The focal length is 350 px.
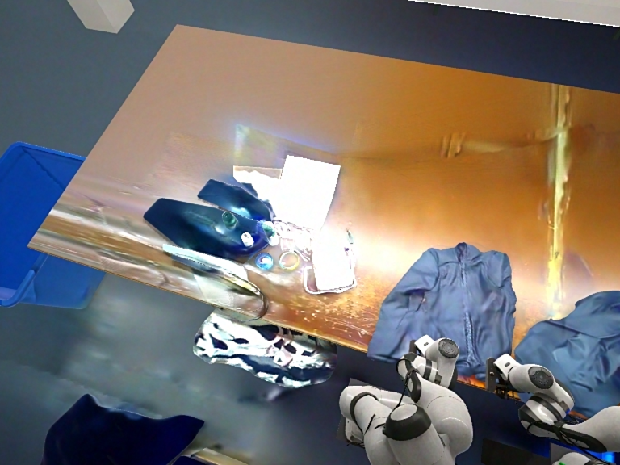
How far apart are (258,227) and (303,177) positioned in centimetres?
41.0

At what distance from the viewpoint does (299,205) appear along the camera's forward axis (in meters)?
1.87

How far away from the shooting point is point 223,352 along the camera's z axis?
5.780 feet

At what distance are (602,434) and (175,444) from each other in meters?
2.03

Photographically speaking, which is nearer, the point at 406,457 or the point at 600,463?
the point at 406,457

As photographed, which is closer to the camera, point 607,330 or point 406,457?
point 406,457

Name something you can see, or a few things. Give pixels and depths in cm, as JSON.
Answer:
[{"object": "large white sheet", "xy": [298, 183], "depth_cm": 193.0}, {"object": "folded dark blue fabric", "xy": [235, 203], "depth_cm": 183.3}]

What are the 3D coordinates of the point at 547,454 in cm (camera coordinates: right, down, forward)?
(133.3, 124.7, 195.8)

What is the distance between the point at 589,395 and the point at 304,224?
4.587ft

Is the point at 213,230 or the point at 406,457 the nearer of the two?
the point at 406,457

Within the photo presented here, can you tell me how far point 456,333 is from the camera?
1.55 meters

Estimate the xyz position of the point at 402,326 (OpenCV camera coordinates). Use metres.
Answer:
(0.416, 0.424, 1.572)

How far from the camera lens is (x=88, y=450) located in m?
1.98

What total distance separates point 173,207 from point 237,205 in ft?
1.15

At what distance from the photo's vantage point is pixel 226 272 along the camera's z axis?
170.4 cm

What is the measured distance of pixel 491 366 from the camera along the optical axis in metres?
1.30

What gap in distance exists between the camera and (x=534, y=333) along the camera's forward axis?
1509 millimetres

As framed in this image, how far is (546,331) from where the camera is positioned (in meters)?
1.52
